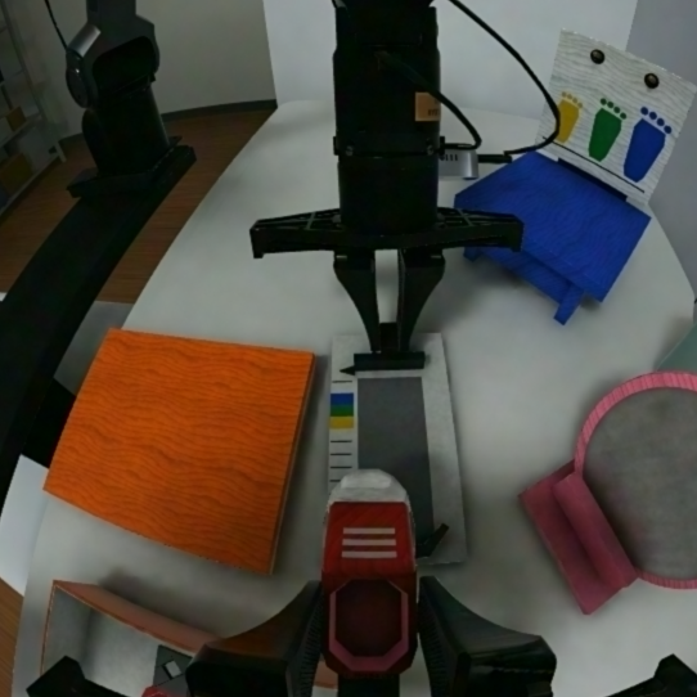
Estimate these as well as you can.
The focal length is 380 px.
What distance is the spot at pixel (405, 536) from the camera at, in centimetres? Roughly is fine. 14 centimeters
Which one is less deep in the scene, the white footprint panel at (608, 107) or the shoe at (383, 643)? The shoe
hey which is further back, the flat orange slab at (167, 448) or the pink stand at (569, 497) The flat orange slab
Okay, the spot at pixel (229, 454) versus the spot at pixel (324, 136): which one's closer to the camera? The spot at pixel (229, 454)
Which is further into the scene, the spot at pixel (302, 14) or the spot at pixel (522, 387)? The spot at pixel (302, 14)
Give the depth of the spot at pixel (624, 153) relative to the camera. In centimetres, please. Roughly is fine. 25 centimeters
Could you estimate how far the spot at pixel (337, 298) is from the camera, in centimetres? Roughly is fine. 33 centimeters
